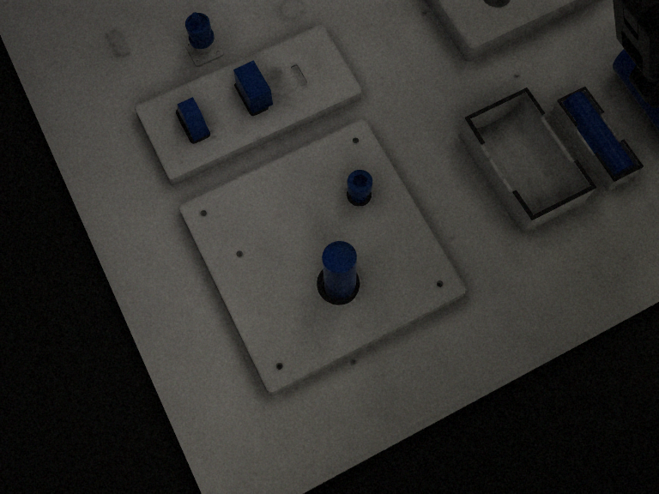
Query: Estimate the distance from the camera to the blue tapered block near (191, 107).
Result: 40.4 centimeters
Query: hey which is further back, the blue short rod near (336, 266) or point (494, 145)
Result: point (494, 145)
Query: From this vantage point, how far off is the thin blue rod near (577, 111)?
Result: 41.1 centimeters
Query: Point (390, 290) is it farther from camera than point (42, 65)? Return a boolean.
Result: false
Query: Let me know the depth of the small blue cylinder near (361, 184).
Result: 39.0 centimeters
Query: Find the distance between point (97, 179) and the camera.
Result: 41.8 centimeters
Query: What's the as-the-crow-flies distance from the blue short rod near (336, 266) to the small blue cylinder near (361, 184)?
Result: 6.0 centimeters
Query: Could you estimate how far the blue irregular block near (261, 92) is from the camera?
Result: 40.7 centimeters
